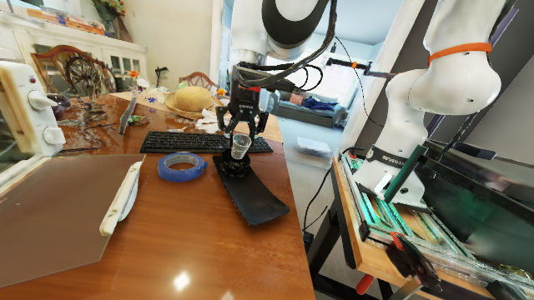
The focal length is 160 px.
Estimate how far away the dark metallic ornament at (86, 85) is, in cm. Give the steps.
True size ~ 10.1 cm
Edges: (71, 88), (100, 83)
Size in pixels = sqrt((100 - 71)**2 + (88 - 83)**2) = 29 px
Depth = focal length * true size / size in pixels = 160 * 10.1 / 29 = 55.7 cm
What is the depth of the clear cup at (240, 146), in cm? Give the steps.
True size ~ 7.0 cm
Edges: (239, 158), (242, 134)
Size in pixels = sqrt((242 - 239)**2 + (158 - 134)**2) = 24 px
Depth = focal length * true size / size in pixels = 160 * 7.0 / 24 = 46.7 cm
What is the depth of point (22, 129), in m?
0.30
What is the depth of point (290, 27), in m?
0.25
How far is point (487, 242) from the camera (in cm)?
38.8
